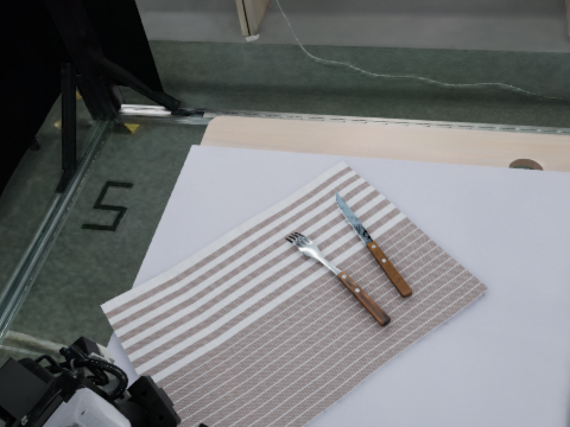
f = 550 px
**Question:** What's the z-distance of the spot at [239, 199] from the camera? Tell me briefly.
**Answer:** 89.9 cm, roughly.

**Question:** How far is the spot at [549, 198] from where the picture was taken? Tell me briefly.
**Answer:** About 83.8 cm.

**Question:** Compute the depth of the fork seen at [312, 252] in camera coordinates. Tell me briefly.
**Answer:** Roughly 80.7 cm.

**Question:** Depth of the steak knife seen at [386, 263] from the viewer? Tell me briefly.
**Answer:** The depth is 78.6 cm.

